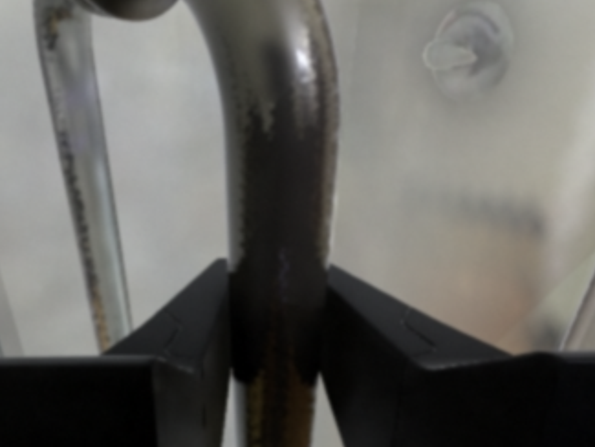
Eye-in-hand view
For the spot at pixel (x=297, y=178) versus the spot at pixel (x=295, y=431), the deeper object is the spot at pixel (x=295, y=431).
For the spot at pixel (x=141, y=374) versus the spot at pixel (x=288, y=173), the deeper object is the spot at pixel (x=288, y=173).
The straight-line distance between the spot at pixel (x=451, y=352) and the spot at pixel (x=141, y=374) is 2 inches.
